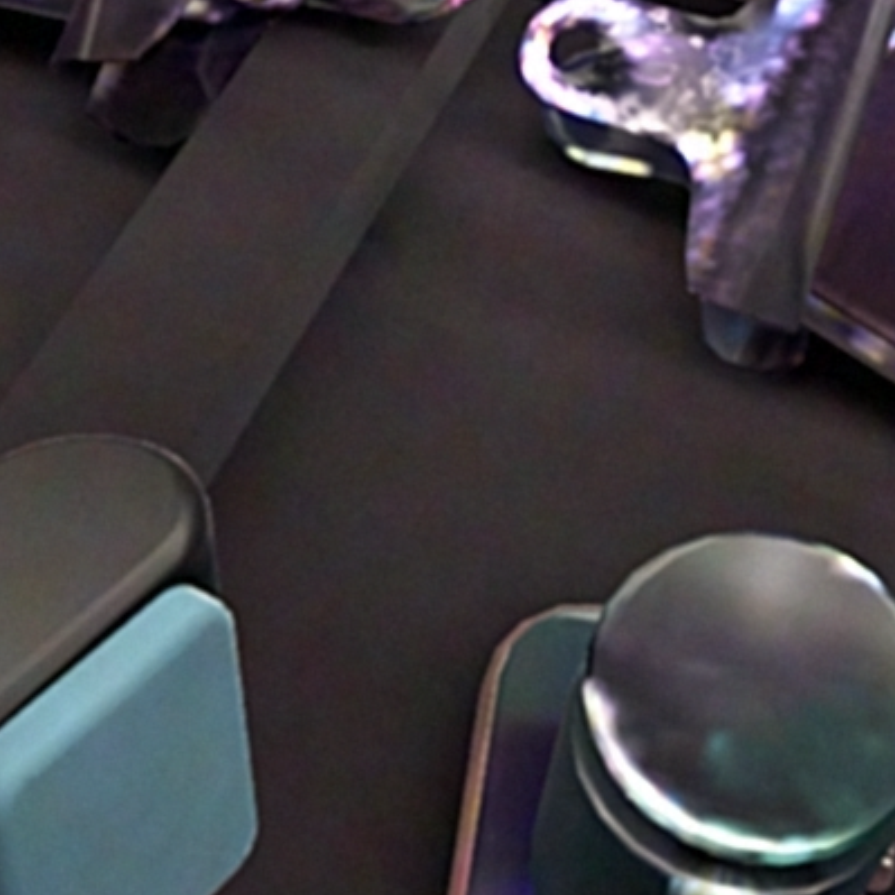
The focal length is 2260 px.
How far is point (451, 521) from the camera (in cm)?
24.5
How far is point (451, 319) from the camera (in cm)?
26.1
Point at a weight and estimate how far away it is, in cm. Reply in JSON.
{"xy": [817, 734], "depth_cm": 18.0}
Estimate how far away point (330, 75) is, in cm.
26.3
